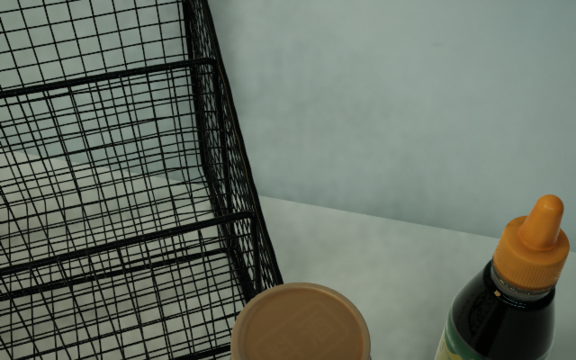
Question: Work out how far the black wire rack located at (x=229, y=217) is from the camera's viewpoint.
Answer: It's 308 millimetres away.

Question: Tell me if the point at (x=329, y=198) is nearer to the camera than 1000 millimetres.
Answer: Yes.

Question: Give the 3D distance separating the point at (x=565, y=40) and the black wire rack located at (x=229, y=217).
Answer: roughly 224 millimetres

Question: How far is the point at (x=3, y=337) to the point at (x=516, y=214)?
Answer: approx 375 millimetres

